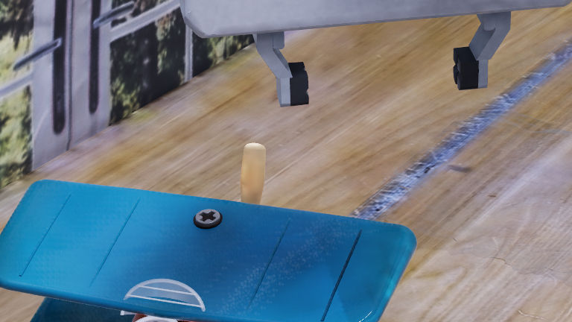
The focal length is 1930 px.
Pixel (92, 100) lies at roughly 1.61 metres from the camera.
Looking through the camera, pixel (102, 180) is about 1.55 metres away.
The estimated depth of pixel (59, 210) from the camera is 1.16 metres.
